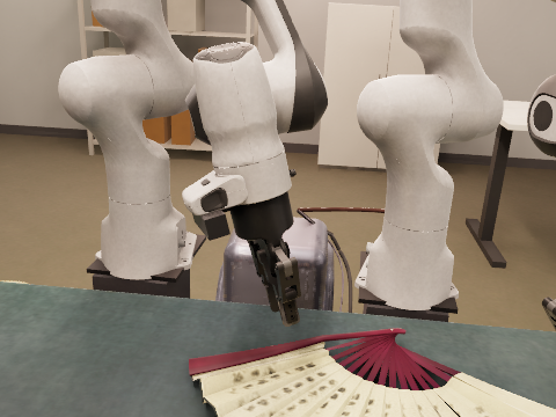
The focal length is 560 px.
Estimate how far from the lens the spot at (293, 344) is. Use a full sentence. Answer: The camera is separated from the spot at (293, 344) by 0.808 m.
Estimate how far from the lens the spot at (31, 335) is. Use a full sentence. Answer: The camera is separated from the spot at (31, 335) by 0.854 m.
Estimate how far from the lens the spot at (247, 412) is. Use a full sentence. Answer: The camera is separated from the spot at (247, 412) by 0.679 m.
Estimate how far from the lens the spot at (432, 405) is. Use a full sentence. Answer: The camera is separated from the spot at (432, 405) by 0.720 m.
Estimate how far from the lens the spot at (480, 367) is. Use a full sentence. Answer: The camera is separated from the spot at (480, 367) by 0.818 m.
